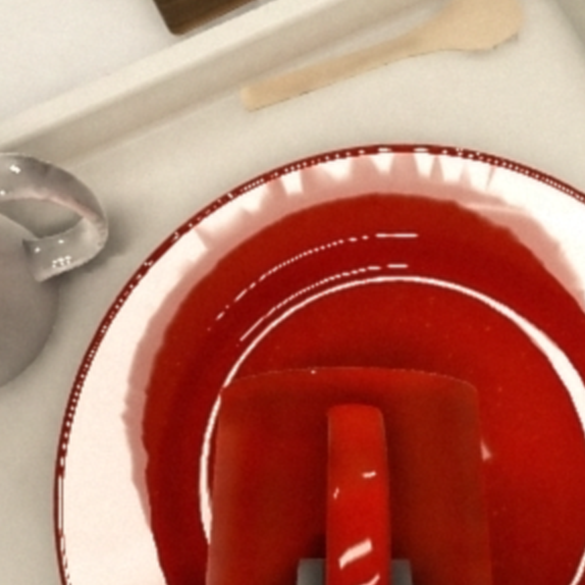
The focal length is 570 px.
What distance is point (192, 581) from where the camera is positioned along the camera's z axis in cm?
21.6

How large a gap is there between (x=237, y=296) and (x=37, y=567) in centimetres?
13.5

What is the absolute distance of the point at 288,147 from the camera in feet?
0.851

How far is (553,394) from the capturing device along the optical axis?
217mm

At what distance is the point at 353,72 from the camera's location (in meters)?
0.262

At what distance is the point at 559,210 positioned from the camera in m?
0.214

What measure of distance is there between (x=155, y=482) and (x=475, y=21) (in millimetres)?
243

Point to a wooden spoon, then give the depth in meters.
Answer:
[494,7], 0.258 meters

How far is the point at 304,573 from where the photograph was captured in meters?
0.111

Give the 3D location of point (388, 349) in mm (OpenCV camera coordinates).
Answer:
(41, 24, 230)

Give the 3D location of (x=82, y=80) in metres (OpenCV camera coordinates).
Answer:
(-0.098, -0.101, 0.287)

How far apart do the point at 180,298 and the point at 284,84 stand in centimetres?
11.1

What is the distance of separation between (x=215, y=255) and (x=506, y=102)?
14.6cm

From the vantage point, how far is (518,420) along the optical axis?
0.711 ft

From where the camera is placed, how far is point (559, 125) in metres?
0.244
